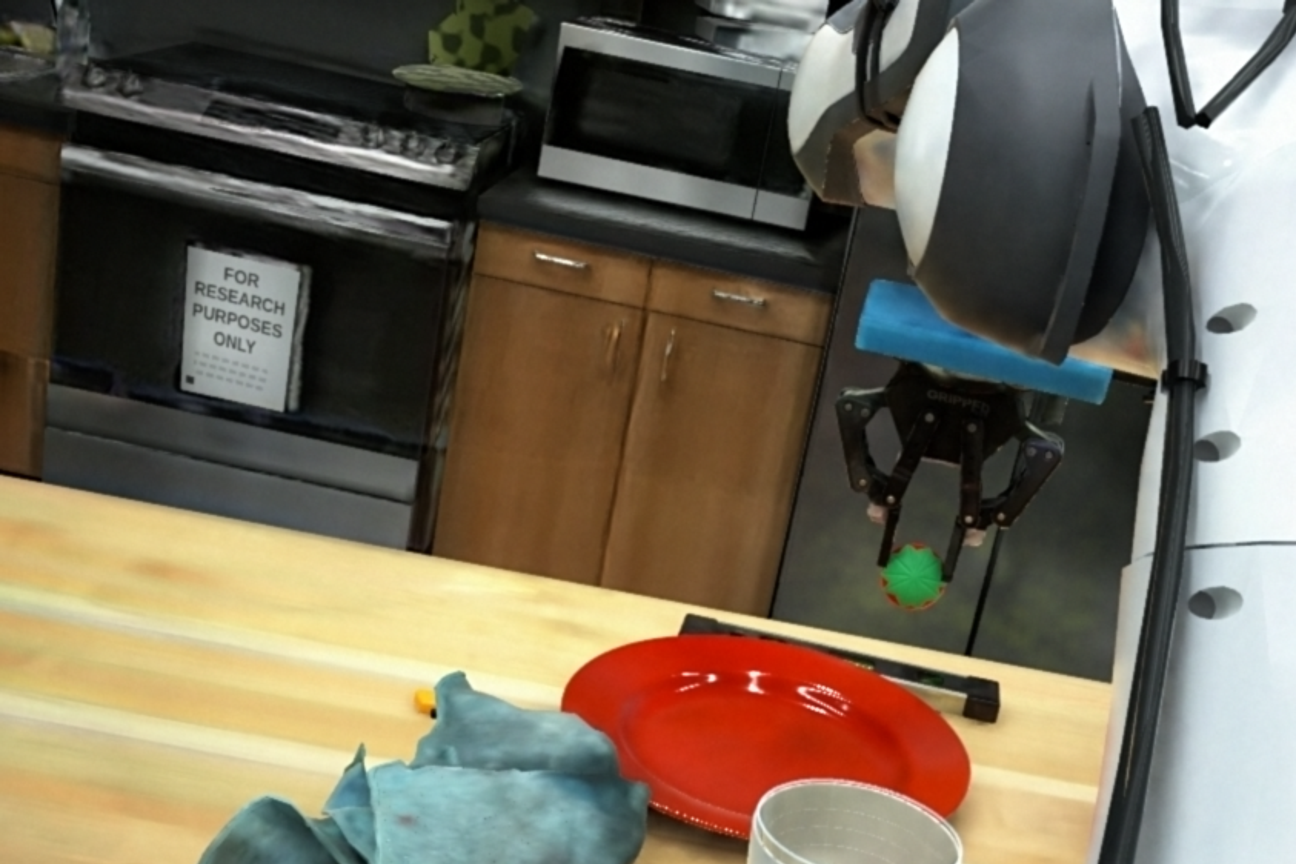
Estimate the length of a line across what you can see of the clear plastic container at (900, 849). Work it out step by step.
True size ≈ 9.7 cm
Opposite edges: (756, 813), (959, 863)
Size in the image = √((959 - 756)² + (863 - 813)²) = 209 px
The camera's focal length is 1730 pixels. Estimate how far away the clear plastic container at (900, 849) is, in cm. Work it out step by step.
Distance = focal length × true size / size in the image = 1730 × 9.7 / 209 = 80.3 cm
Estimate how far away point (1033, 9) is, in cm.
44.8
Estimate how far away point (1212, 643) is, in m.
0.350
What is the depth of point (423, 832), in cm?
81.3
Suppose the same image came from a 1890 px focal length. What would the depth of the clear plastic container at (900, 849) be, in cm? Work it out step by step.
Distance = focal length × true size / size in the image = 1890 × 9.7 / 209 = 87.7 cm
